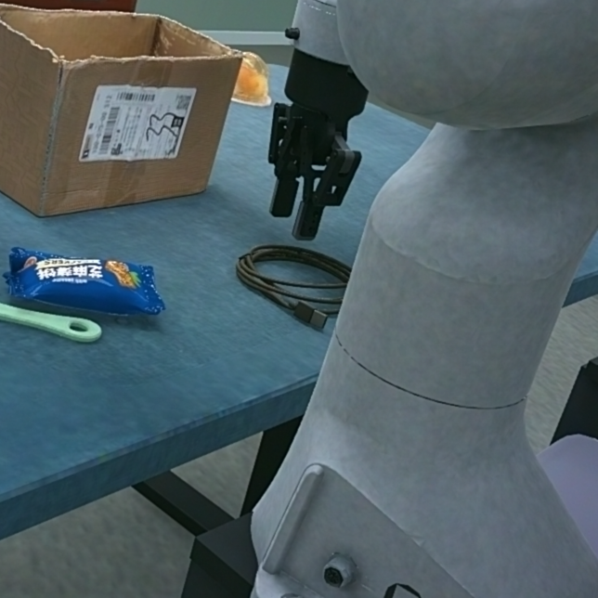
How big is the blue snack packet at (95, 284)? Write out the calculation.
True size ~ 12.1 cm
Endpoints: (4, 272), (157, 293)
Apparent size = sqrt((157 - 4)**2 + (293 - 272)**2) = 154 px
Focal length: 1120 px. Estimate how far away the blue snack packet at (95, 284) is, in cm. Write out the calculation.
Distance from the camera = focal length * true size / apparent size = 1120 * 12.1 / 154 = 88.0 cm
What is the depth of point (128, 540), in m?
1.841
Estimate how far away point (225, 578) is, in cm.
62.1
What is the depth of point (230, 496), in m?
2.024
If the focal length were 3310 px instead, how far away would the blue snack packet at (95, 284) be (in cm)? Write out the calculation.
Distance from the camera = focal length * true size / apparent size = 3310 * 12.1 / 154 = 260.1 cm
